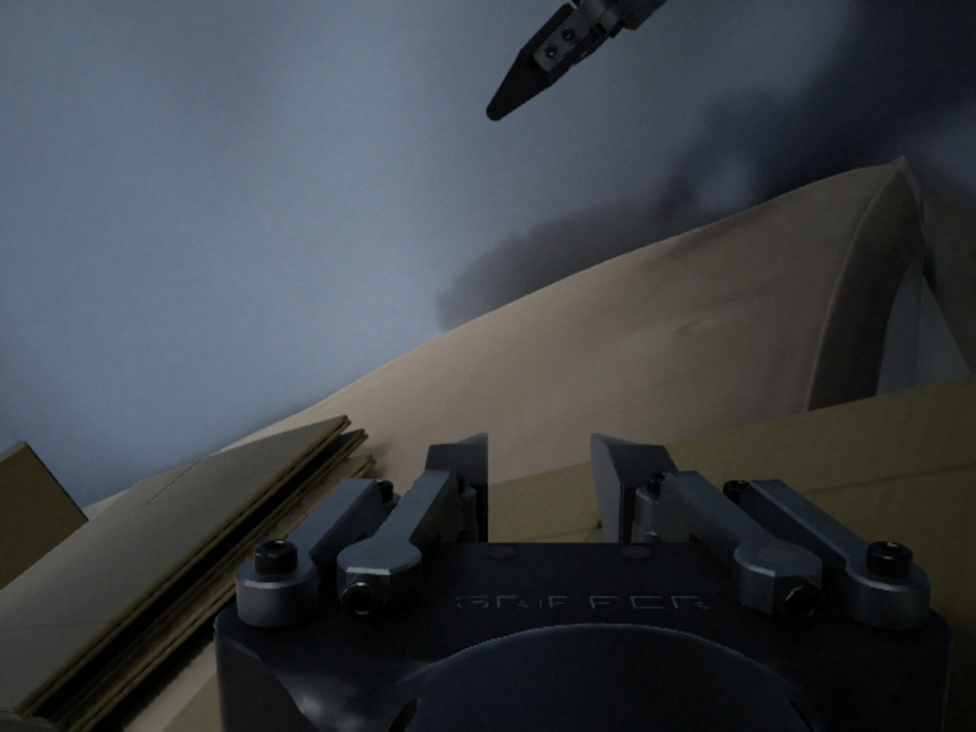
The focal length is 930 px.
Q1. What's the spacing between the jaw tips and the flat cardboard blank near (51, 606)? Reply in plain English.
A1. I estimate 37.6 centimetres.

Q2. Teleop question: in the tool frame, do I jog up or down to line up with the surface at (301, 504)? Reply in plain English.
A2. To aim directly at the surface at (301, 504), the end effector must shift, in its own frame, down.

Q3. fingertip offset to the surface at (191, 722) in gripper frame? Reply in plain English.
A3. It needs 12.3 centimetres left, 13.2 centimetres down and 8.3 centimetres forward.

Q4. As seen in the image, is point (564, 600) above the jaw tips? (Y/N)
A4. N.

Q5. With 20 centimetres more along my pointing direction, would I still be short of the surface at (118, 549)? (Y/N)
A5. Y

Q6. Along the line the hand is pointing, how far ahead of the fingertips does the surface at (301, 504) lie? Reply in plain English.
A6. 23.8 centimetres or so.

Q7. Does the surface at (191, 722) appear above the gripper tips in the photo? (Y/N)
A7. N.

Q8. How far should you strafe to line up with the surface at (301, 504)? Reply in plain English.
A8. Around 11.3 centimetres left.

